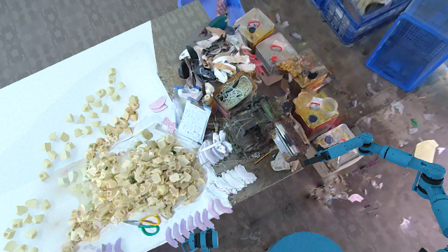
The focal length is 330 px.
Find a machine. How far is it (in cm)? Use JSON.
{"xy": [263, 125], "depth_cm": 164.5}
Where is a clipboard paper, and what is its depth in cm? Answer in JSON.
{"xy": [193, 114], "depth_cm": 181.7}
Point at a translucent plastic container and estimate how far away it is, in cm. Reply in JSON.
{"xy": [268, 59], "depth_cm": 244.4}
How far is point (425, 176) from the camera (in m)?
1.385
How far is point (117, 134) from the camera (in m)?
1.873
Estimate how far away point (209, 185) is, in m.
1.767
